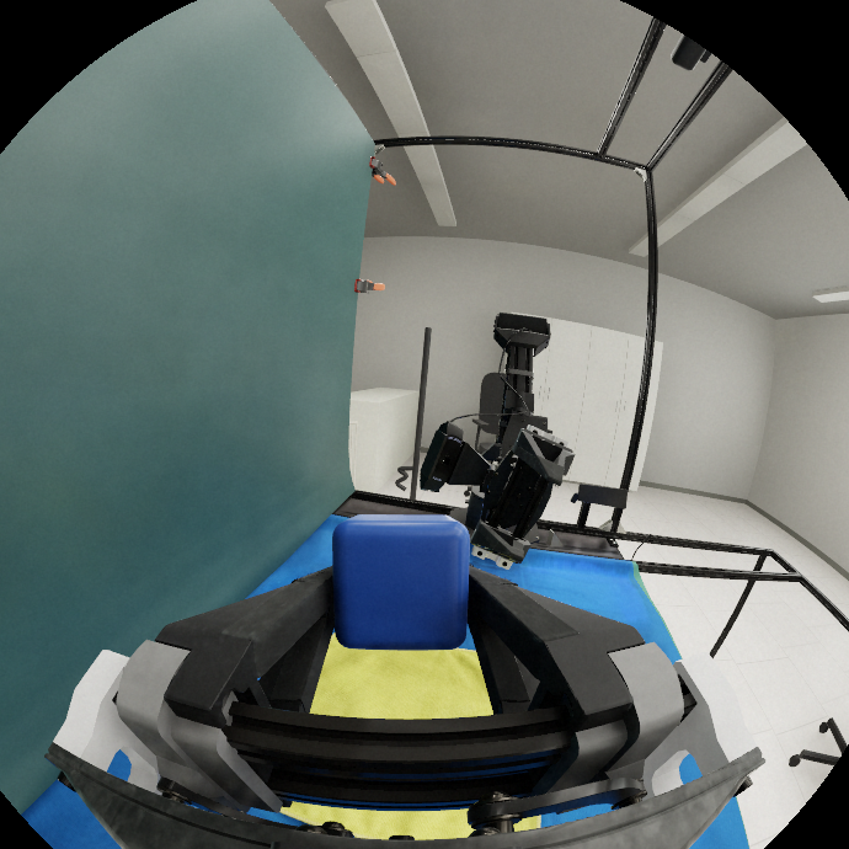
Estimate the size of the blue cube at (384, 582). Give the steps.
Physical size ≈ 4.4 cm
Opposite edges: (333, 582), (468, 582)
Size in the image = 468 − 333 = 135 px
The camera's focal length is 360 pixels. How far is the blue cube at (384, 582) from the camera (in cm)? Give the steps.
Distance = focal length × physical size / size in the image = 360 × 4.4 / 135 = 11.7 cm
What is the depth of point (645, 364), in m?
0.695
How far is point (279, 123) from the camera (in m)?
0.348
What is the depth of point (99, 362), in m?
0.237
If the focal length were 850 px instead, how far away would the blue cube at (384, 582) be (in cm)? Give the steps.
Distance = focal length × physical size / size in the image = 850 × 4.4 / 135 = 27.7 cm
